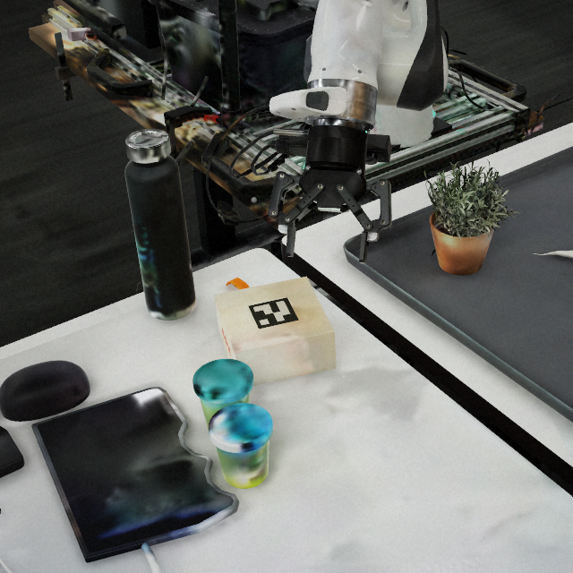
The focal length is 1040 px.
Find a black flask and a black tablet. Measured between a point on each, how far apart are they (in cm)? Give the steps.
Black flask: at (160, 230), depth ~ 136.6 cm
Black tablet: at (144, 483), depth ~ 118.1 cm
Gap in the image plane ~ 29.9 cm
Depth gap = 136.6 - 118.1 = 18.5 cm
Distance = sqrt(gap in the image plane**2 + depth gap**2) = sqrt(29.9**2 + 18.5**2) = 35.2 cm
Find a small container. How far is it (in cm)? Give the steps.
Pixel: (239, 475)
Edges: (222, 469), (268, 462)
Apparent size = sqrt((268 - 222)**2 + (469 - 462)**2) = 47 px
Physical size ~ 5.3 cm
Distance from the camera = focal length * physical size / apparent size = 1040 * 5.3 / 47 = 117.3 cm
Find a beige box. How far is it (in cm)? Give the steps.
Pixel: (272, 329)
Edges: (222, 342), (328, 320)
Apparent size = sqrt((328 - 222)**2 + (342 - 320)**2) = 108 px
Physical size ~ 14.4 cm
Distance from the camera = focal length * physical size / apparent size = 1040 * 14.4 / 108 = 138.7 cm
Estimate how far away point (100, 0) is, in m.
2.47
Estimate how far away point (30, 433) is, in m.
1.27
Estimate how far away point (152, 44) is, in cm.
233.1
